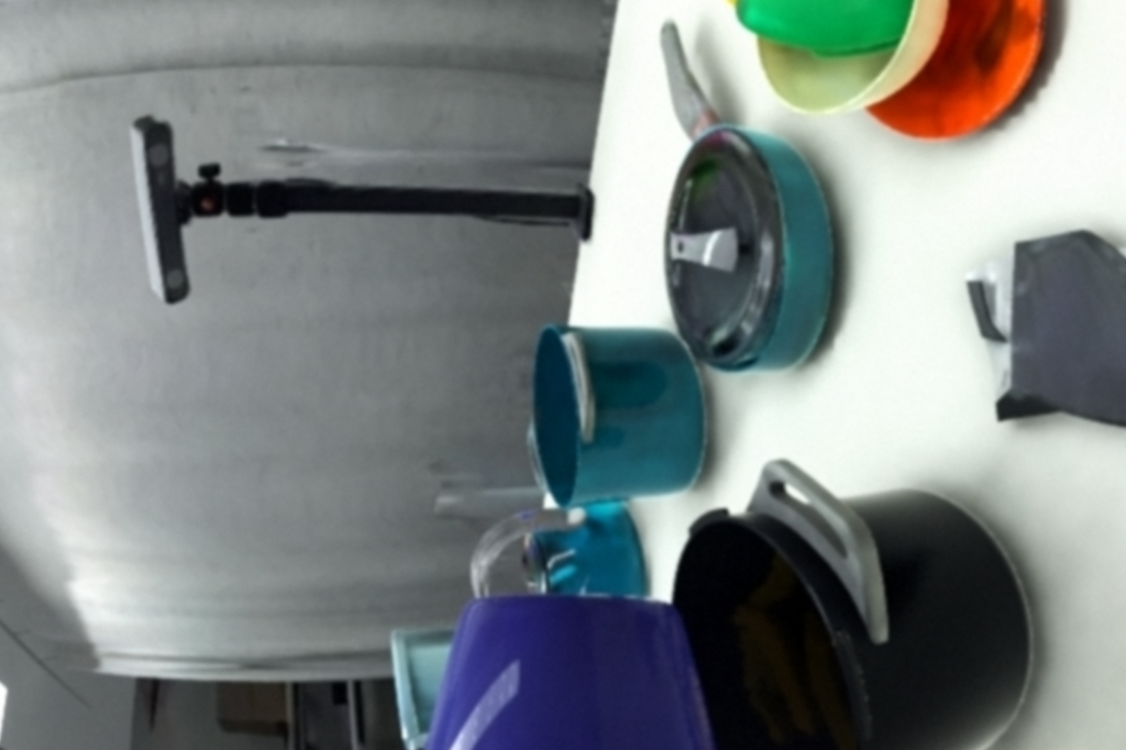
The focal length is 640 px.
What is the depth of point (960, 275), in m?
0.190
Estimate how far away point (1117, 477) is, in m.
0.133
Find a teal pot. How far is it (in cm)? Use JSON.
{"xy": [613, 419], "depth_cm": 34.2}
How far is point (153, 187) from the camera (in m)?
0.430
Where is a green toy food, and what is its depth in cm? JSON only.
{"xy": [846, 17], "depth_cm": 17.1}
